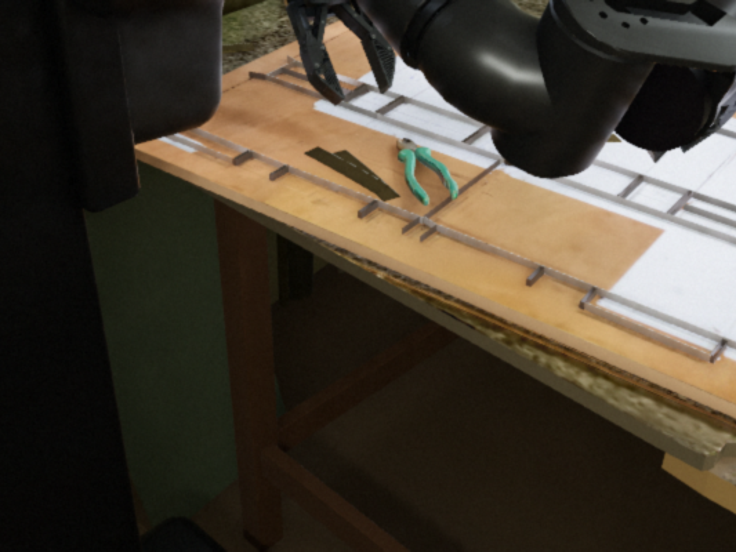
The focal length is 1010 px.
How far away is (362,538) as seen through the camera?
1.748m

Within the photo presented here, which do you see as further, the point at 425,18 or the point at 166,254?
the point at 166,254

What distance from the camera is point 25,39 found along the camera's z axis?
0.848 meters

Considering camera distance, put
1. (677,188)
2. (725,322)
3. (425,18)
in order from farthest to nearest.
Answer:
(677,188)
(725,322)
(425,18)

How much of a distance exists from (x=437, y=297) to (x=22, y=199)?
424mm

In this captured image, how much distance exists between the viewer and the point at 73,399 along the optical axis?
1061 millimetres

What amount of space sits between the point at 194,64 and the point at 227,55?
0.627 metres

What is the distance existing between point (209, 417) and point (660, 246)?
1.242 metres

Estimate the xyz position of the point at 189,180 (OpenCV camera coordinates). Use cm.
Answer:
(-22.1, -11.9, 125.4)

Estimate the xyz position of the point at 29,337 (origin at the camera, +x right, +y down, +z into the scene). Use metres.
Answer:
(-0.329, 0.060, 0.984)

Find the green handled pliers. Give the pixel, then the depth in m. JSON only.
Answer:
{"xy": [423, 155], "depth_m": 1.251}

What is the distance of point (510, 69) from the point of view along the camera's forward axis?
0.632 metres

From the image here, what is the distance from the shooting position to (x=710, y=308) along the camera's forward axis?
1031 mm

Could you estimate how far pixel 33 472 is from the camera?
106.4 centimetres

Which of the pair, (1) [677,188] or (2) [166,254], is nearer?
(1) [677,188]

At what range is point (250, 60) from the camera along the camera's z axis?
156.3cm

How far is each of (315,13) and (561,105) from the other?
69.5 cm

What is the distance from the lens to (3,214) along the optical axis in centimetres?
90.4
